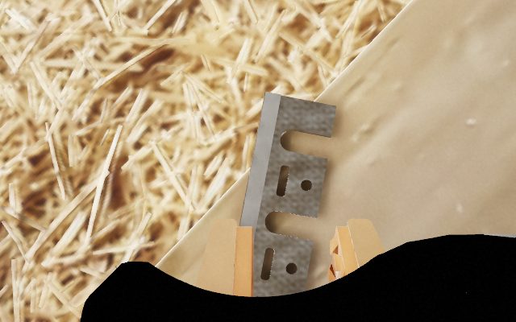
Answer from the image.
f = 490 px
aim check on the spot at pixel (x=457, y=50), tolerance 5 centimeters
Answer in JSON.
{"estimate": false}
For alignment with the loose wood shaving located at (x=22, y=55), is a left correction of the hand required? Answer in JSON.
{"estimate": true}
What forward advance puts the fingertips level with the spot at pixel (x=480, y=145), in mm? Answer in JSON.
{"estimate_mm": 78}
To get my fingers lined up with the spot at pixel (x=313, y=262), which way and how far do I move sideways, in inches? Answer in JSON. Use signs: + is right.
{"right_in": 0.5}
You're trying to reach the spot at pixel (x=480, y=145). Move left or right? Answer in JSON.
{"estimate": "right"}
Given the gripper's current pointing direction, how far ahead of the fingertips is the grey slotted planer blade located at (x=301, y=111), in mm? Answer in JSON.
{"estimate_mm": 80}
